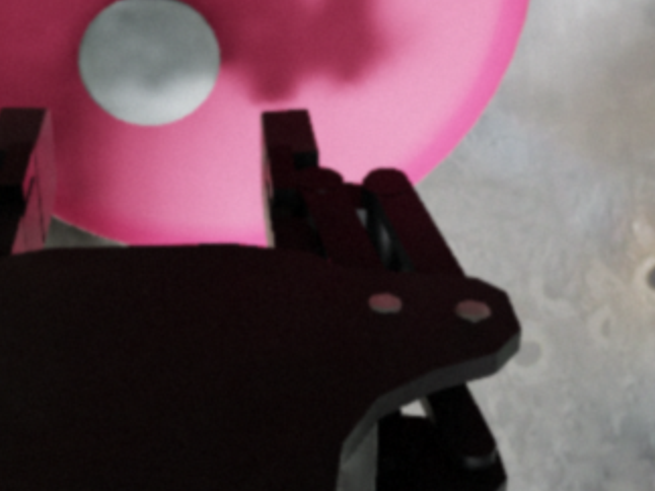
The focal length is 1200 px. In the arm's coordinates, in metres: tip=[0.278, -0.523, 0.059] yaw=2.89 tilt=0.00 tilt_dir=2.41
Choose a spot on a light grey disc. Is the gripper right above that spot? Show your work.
Light grey disc: at (165, 80)
Spot straight below the gripper: (160, 87)
Gap right in the picture ≈ 0.001 m
Gap up in the picture ≈ 0.002 m
Picture right, in the arm's axes = (cos(yaw), sin(yaw)) = (cos(2.89), sin(2.89)) = (-0.969, 0.249)
Picture up, in the arm's axes = (-sin(yaw), cos(yaw)) = (-0.249, -0.969)
Move = gap right × picture right + gap up × picture up = 0.001 × (-0.969, 0.249) + 0.002 × (-0.249, -0.969) = (-0.001, -0.002) m
New position = tip + move = (0.278, -0.523) + (-0.001, -0.002) = (0.277, -0.525) m
Length of the move = √((-0.001)² + (-0.002)²) = 0.002 m
Lined up (within 0.02 m)? 0.002 < 0.02, so yes
